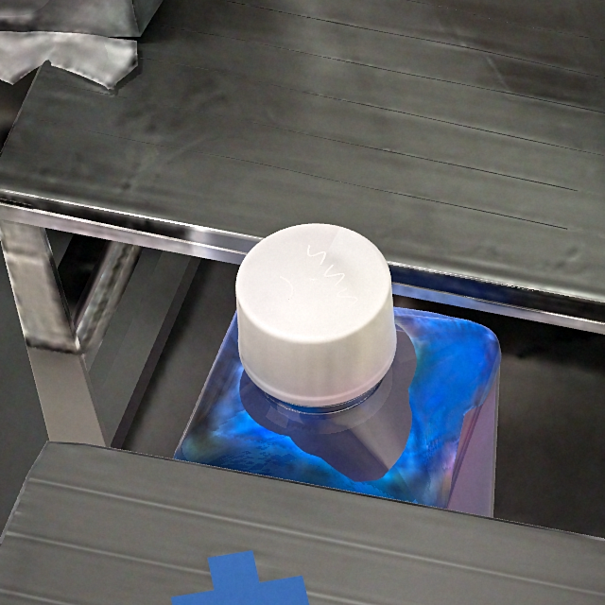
Find the distance between the spot at <258, 522> and the camera. Give it in cm. No need to be exact. Write numbers in words.
Fifty-one centimetres
Give the depth of the spot at <277, 527> relative to the camera. Give it in cm. No need to be exact. Write numbers in words.
Fifty-one centimetres
What's the straight distance from the white bottle cap at <348, 337> over to the spot at <212, 453> (cm)? No need to be exact. Write numbers in words.
Five centimetres
